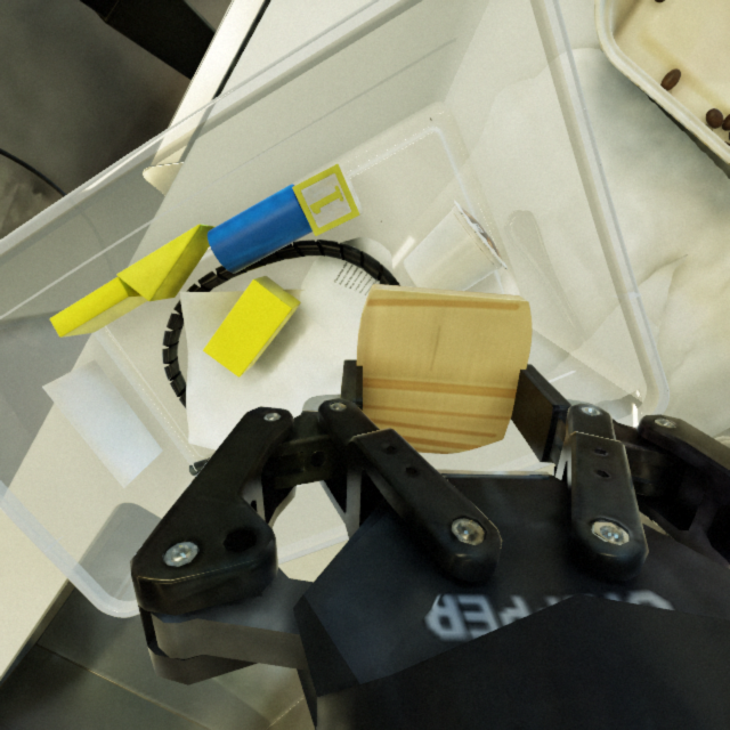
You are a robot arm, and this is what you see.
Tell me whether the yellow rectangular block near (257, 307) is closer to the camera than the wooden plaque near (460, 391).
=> No
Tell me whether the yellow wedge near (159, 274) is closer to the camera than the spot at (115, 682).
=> Yes
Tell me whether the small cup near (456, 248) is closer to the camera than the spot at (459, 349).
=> No
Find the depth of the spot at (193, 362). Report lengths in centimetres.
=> About 29.6 centimetres from the camera.
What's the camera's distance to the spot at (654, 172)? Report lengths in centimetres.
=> Maybe 24.8 centimetres.
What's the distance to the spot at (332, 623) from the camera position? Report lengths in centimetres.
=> Looks like 6.3 centimetres.
